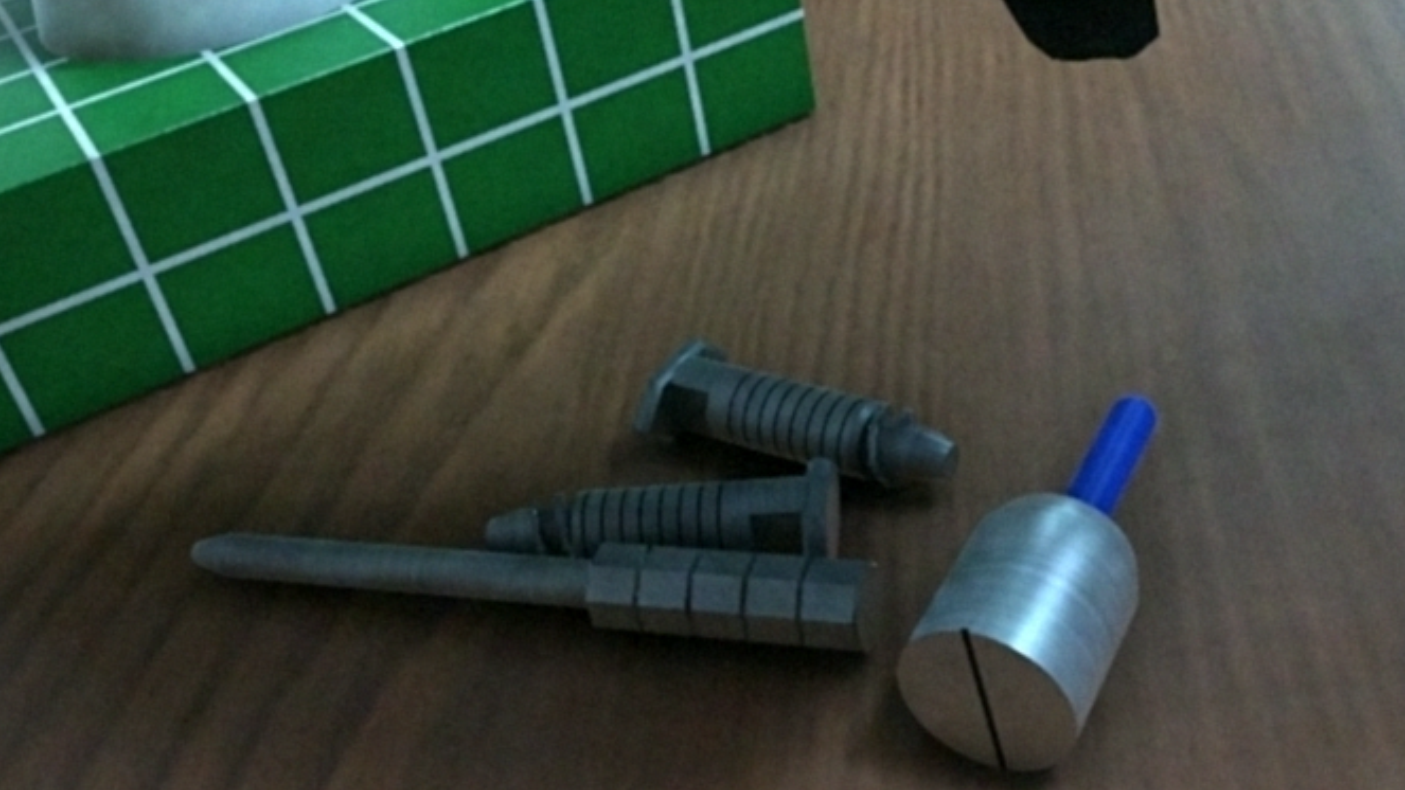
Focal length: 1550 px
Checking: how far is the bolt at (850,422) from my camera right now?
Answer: The bolt at (850,422) is at a depth of 8.1 inches.
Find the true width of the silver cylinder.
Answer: The physical width of the silver cylinder comes out to 0.8 inches.
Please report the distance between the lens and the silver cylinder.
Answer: The distance between the camera and the silver cylinder comes out to 6.3 inches.
